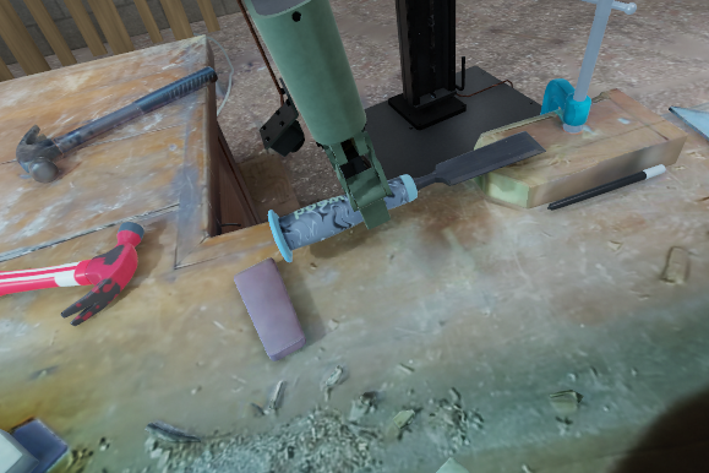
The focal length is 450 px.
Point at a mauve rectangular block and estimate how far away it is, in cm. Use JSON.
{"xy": [273, 331], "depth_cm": 37.3}
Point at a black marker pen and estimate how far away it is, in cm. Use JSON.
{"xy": [660, 167], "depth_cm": 45.1}
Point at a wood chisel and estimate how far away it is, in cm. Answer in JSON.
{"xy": [410, 186], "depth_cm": 40.9}
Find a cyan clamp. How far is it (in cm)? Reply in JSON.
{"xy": [578, 113], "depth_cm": 44.1}
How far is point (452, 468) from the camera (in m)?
0.213
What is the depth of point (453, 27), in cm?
117.9
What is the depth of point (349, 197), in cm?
34.0
